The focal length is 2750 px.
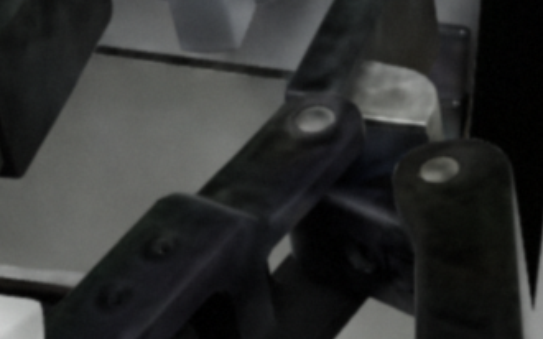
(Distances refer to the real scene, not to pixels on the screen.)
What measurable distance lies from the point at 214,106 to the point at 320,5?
1.16 inches

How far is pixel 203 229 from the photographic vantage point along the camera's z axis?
0.317m

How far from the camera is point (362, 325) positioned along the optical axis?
18.26 inches

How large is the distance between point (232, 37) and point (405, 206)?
77mm

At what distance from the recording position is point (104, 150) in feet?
1.466

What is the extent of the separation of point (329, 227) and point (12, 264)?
0.471ft

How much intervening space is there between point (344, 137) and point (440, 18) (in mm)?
84

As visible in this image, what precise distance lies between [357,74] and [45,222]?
0.124m

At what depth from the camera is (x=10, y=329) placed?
0.193 m

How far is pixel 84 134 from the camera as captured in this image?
1.460ft

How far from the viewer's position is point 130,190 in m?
0.452

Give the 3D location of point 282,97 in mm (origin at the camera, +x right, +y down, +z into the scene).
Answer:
(2, -11, 431)

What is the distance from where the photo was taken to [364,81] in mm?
348

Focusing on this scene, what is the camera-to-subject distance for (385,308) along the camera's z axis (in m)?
0.460

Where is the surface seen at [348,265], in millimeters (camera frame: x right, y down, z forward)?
(9, 12, 339)

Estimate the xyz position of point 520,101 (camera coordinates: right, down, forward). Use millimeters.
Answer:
(37, -10, 411)

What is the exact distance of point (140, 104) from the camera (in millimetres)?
438
